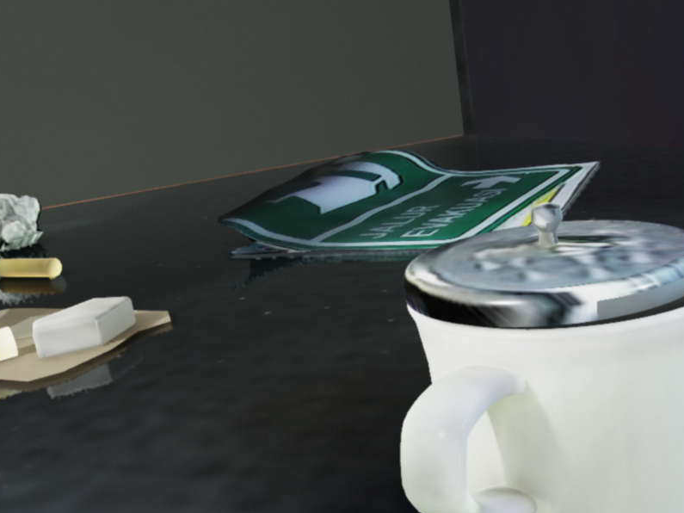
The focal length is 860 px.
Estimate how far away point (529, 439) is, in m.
0.194
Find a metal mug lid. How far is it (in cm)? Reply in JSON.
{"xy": [498, 284], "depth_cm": 19.4}
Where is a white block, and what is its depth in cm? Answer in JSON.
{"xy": [70, 324], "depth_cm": 41.9}
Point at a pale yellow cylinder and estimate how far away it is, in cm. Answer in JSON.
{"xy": [24, 267], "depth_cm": 63.3}
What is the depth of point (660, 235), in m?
0.217
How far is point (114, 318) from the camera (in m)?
0.438
